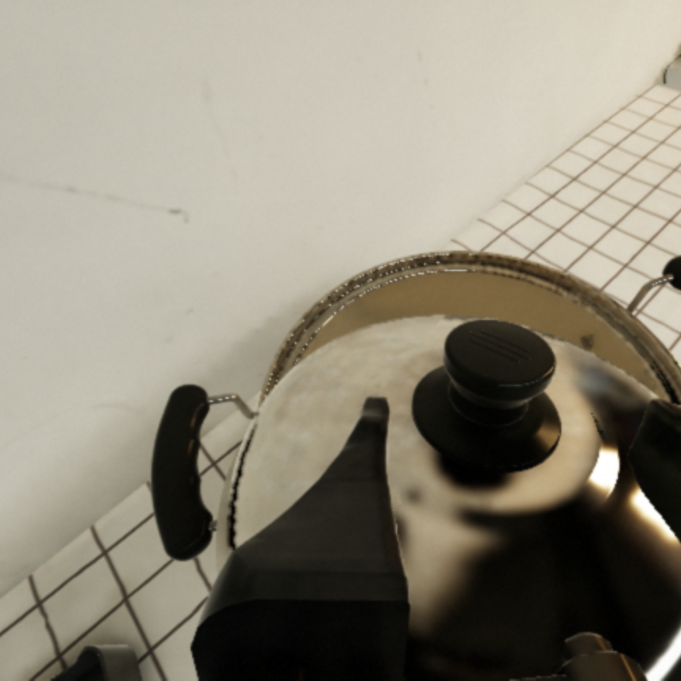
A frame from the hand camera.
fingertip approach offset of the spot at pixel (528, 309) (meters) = 0.17
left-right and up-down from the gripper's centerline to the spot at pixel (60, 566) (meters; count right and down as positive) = [-0.26, 0.20]
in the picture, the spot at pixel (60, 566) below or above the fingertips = below
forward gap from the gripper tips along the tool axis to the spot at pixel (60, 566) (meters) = 0.11
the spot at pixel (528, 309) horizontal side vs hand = right
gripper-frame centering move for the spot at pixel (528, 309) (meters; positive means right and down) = [0.07, 0.03]
